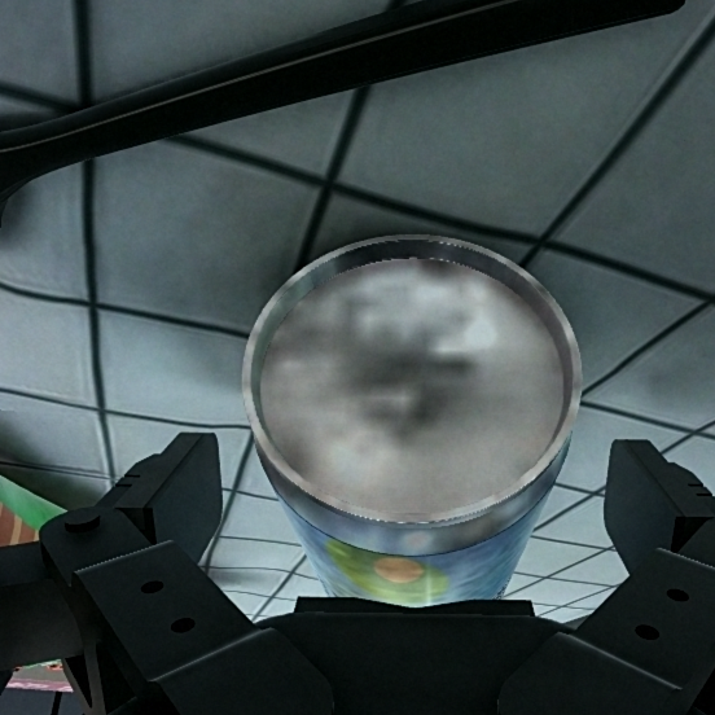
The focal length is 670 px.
I'm trying to aim at the spot at pixel <134, 363> — tell me the sideways and up/down shift.
Left: 0.063 metres / up: 0.022 metres.
I'm trying to aim at the spot at pixel <17, 386> — tell me the sideways and up/down shift.
Left: 0.096 metres / up: 0.014 metres.
I'm trying to aim at the spot at pixel <167, 411> — tell me the sideways and up/down shift.
Left: 0.063 metres / up: 0.005 metres.
camera to the spot at pixel <167, 411> distance pls
Roughly 0.172 metres.
Along the gripper's forward direction, how far do the fingertips have left to the spot at pixel <134, 363>?
Roughly 0.006 metres.
In gripper-forward terms, how far away is the spot at pixel <17, 386> from the tips?
Roughly 0.013 metres.
